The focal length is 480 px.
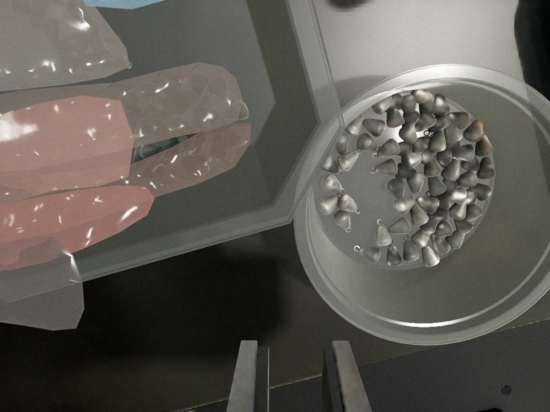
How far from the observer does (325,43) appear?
0.239 metres

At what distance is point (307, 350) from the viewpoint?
0.935ft

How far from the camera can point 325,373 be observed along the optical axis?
0.118m

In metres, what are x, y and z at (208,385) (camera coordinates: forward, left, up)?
(0.291, 0.041, -0.110)

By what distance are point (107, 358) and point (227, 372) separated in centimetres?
7.2

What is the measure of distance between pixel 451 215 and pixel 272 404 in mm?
402

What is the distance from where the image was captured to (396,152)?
24.3cm

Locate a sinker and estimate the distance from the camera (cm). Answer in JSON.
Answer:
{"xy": [342, 215], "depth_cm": 25.2}

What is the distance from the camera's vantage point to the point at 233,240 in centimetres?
26.6

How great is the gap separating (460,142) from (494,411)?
0.454m

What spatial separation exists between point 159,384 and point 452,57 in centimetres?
24.8

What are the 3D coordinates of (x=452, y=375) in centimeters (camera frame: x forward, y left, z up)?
(55.9, -20.7, -19.8)

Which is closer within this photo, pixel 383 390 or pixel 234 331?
pixel 234 331

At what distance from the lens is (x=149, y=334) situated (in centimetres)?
28.2

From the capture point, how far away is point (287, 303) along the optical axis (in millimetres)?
277

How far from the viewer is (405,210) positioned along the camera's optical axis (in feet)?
0.823

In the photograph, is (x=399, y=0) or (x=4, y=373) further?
(x=4, y=373)

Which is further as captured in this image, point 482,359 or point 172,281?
point 482,359
